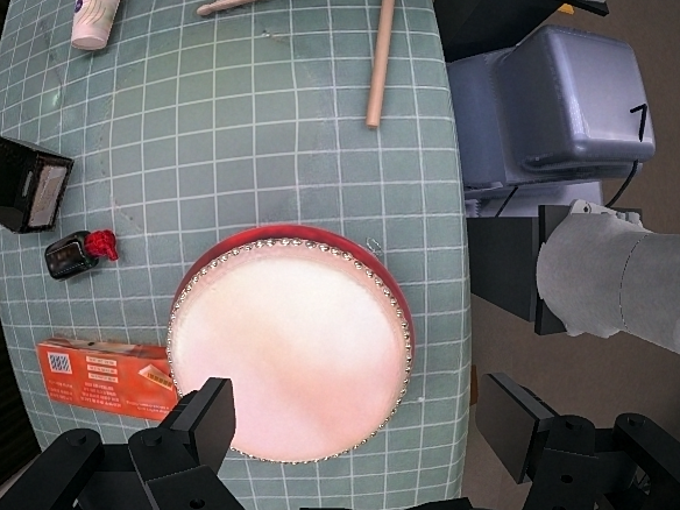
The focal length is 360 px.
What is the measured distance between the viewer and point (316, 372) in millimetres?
284

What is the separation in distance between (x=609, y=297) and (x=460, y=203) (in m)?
0.21

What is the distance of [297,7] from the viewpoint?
376mm

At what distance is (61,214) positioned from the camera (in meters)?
0.38

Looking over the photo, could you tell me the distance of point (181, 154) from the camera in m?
0.39

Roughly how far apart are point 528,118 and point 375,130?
0.886 ft

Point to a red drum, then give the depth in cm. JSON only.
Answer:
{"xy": [292, 382], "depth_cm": 28.4}

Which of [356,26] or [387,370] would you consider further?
[356,26]

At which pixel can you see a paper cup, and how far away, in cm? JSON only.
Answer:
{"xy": [93, 21], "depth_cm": 31.4}

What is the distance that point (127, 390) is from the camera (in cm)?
36.9

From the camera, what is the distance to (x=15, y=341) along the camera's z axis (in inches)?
15.57

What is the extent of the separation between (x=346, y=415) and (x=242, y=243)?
17.2 cm

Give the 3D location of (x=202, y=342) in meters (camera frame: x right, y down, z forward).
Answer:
(-0.115, 0.073, 0.277)

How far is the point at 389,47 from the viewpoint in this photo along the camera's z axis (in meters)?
0.39

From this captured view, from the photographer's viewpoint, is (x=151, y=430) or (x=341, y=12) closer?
(x=151, y=430)

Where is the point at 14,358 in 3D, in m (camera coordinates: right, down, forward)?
(-0.536, 0.167, 0.398)

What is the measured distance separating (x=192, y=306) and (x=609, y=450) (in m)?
0.28

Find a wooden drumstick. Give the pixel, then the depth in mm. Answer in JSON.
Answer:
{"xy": [385, 41], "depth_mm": 370}

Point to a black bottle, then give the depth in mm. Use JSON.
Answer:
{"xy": [66, 252], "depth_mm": 349}

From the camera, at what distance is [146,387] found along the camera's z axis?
36.9 cm

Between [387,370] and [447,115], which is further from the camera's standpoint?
[447,115]

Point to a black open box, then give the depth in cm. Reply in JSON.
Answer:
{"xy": [0, 153], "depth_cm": 31.5}
